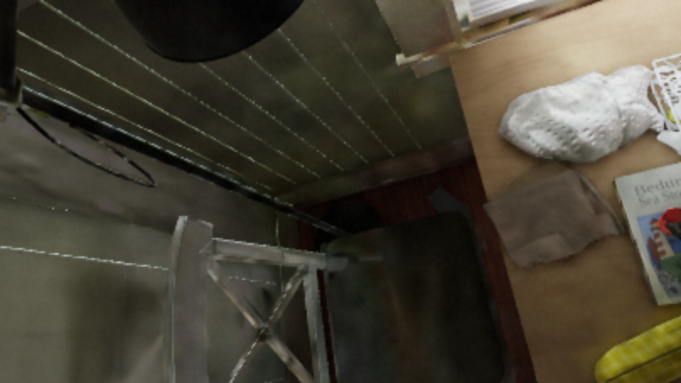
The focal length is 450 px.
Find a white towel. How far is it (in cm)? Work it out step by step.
Pixel: (538, 118)
Endpoints: (568, 82), (594, 160)
Span in the image = √((594 − 568)² + (160 − 82)²) = 82 px
True span ≈ 14.2 cm
Depth = focal length × true span ÷ span in the image = 450 × 14.2 ÷ 82 = 77.9 cm
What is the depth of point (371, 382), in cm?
102.1
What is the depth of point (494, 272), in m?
1.465
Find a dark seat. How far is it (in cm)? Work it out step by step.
Pixel: (395, 279)
Endpoints: (335, 332), (486, 295)
Span in the image = √((486 − 335)² + (332 − 295)²) = 155 px
True span ≈ 37.1 cm
Depth = focal length × true span ÷ span in the image = 450 × 37.1 ÷ 155 = 107.7 cm
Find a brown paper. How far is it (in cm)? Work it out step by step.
Pixel: (540, 206)
Endpoints: (502, 242), (598, 189)
Span in the image = √((598 − 502)² + (242 − 189)²) = 110 px
True span ≈ 18.0 cm
Depth = focal length × true span ÷ span in the image = 450 × 18.0 ÷ 110 = 73.6 cm
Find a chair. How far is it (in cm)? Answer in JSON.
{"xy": [189, 333], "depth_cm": 79.4}
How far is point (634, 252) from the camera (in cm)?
70.6
